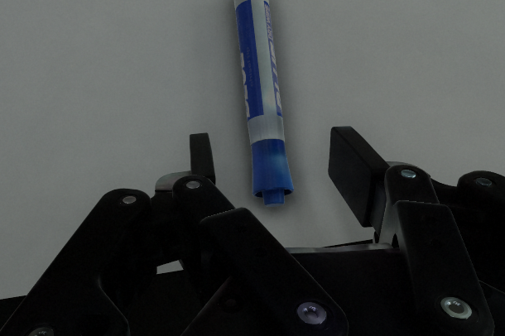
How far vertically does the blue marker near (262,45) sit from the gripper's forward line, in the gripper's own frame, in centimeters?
Up 2.9 centimetres.
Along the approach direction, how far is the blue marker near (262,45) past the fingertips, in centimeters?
5.9 centimetres.
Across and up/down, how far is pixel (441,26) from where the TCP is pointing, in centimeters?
Right 10.8 centimetres, up 3.4 centimetres.
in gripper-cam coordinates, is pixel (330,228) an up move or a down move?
Down.
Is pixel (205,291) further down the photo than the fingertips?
Yes.
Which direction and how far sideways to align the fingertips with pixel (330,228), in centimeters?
Right 3.5 centimetres.
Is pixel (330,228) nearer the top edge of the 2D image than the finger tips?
No.
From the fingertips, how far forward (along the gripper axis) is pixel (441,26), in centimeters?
8.1 centimetres.
